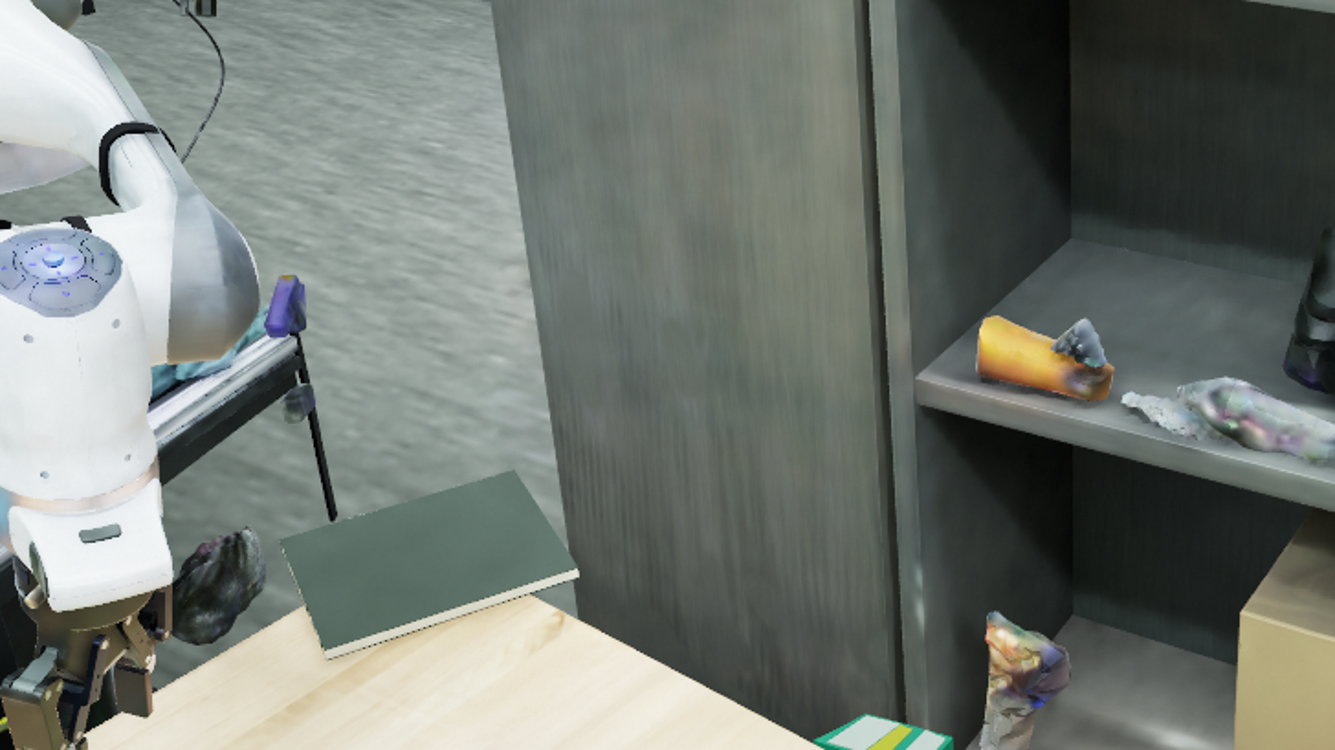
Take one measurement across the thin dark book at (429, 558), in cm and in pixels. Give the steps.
Real size ≈ 19.9 cm
Endpoints: (302, 600), (546, 520)
Apparent size = √((546 - 302)² + (600 - 520)²) = 257 px
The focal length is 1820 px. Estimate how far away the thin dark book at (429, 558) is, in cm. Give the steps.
Depth = focal length · real size / apparent size = 1820 · 19.9 / 257 = 140.9 cm
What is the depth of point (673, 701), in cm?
131.7
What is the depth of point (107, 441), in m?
1.017
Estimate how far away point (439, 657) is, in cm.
137.3
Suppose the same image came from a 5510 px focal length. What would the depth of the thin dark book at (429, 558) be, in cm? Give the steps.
Depth = focal length · real size / apparent size = 5510 · 19.9 / 257 = 426.6 cm
